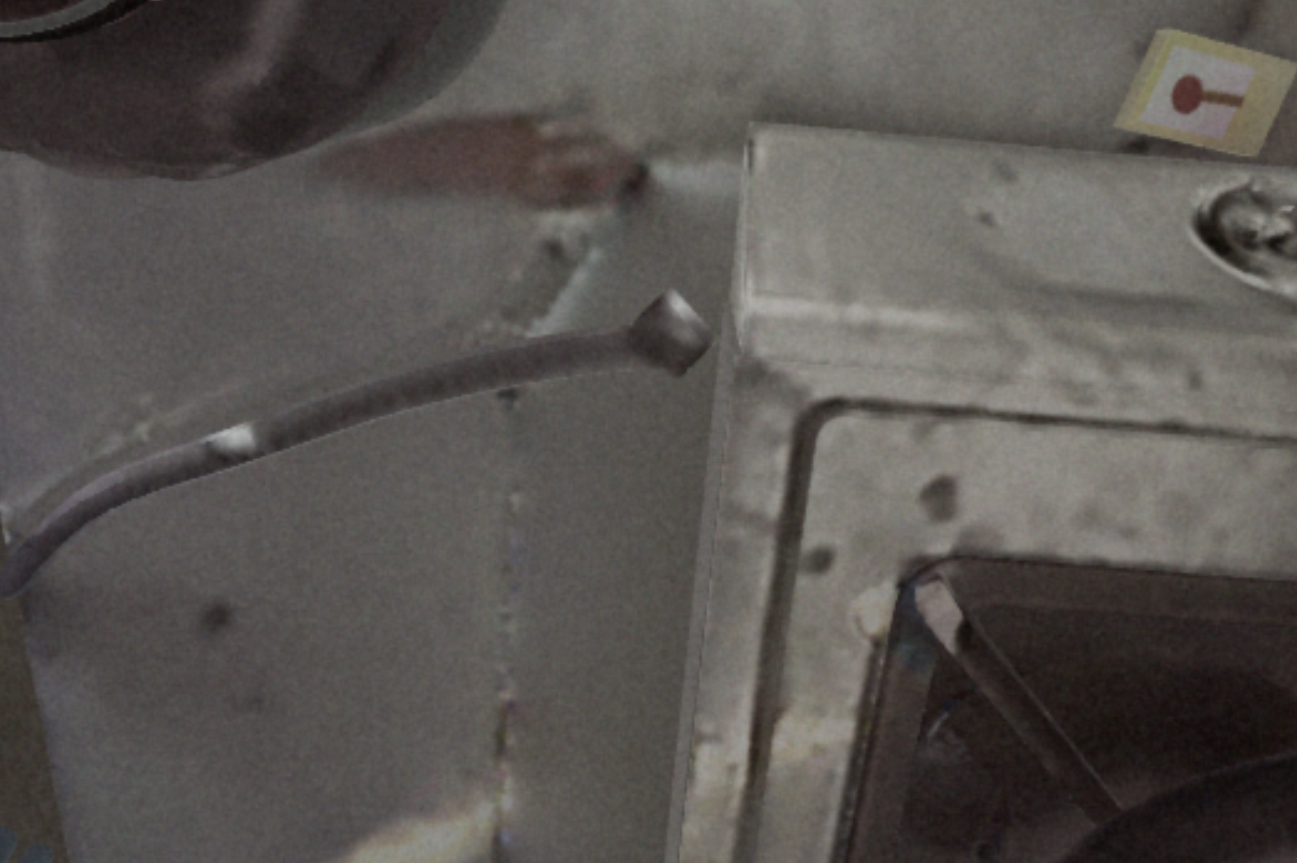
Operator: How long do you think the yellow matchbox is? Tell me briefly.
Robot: My estimate is 2 inches.
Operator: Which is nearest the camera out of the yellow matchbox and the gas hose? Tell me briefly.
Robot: That's the gas hose.
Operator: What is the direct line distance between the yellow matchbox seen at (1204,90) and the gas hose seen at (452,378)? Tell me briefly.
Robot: Just about 10 inches.
